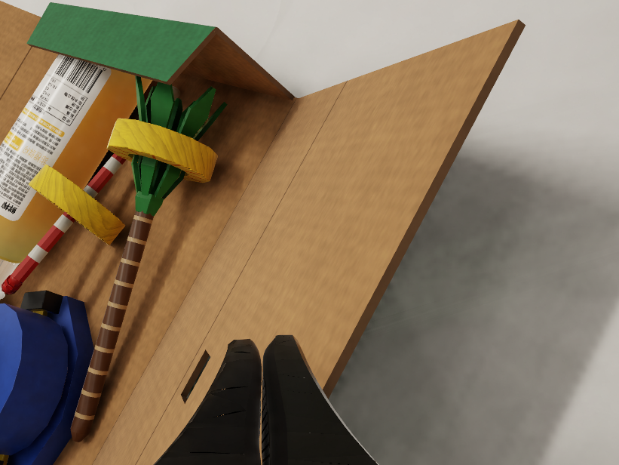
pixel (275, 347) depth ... 115mm
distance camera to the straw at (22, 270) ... 306mm
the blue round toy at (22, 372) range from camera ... 277mm
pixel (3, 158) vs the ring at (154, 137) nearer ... The ring at (154, 137)
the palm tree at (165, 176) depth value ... 294mm
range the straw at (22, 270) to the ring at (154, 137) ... 102mm
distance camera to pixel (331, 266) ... 171mm
